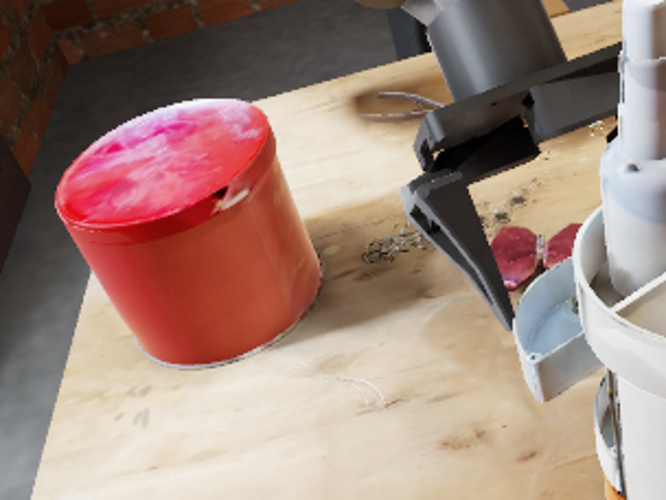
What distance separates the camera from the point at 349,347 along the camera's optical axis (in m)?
0.531

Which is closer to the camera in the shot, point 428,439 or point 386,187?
point 428,439

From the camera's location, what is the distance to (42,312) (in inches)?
78.72

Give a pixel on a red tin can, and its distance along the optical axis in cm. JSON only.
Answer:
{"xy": [163, 294], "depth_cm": 51.5}

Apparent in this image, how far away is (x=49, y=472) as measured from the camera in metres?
0.522

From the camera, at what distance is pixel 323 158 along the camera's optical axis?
2.338 feet

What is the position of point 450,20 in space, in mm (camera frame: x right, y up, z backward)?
(53, 104, -387)

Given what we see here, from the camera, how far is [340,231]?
0.627 metres

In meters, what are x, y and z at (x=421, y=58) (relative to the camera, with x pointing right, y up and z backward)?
(0.084, 0.181, -0.807)

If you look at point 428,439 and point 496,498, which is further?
point 428,439

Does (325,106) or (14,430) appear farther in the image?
(14,430)

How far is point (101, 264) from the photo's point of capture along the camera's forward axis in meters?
0.516

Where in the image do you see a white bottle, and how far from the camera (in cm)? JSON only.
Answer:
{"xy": [656, 134], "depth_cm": 28.1}

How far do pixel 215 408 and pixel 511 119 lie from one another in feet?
0.813

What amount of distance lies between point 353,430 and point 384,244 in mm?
163

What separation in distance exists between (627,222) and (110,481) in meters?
0.337

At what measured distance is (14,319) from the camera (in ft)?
6.595

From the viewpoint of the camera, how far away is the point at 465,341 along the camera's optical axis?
50.7 centimetres

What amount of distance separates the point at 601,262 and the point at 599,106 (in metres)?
0.071
